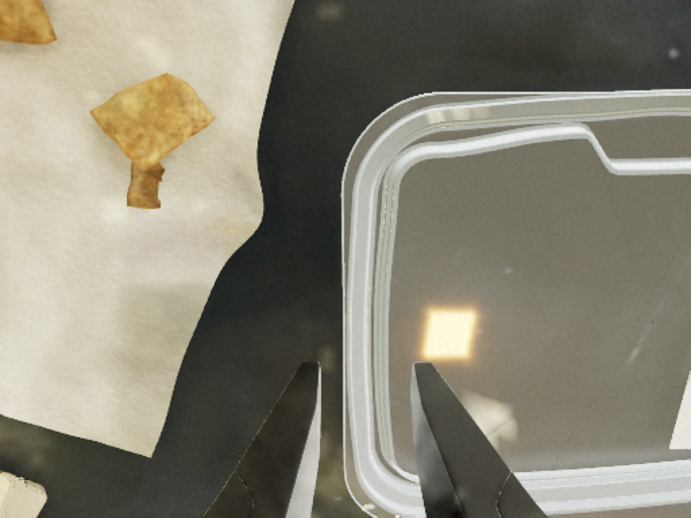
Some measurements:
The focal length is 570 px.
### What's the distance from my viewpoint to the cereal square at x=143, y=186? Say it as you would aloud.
One hundred thirty-two millimetres

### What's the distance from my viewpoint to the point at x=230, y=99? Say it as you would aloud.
One hundred twenty-seven millimetres

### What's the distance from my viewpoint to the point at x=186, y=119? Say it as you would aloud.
One hundred twenty-five millimetres

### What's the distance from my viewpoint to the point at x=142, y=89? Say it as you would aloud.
One hundred twenty-three millimetres

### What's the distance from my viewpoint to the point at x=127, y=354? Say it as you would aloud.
One hundred forty-four millimetres

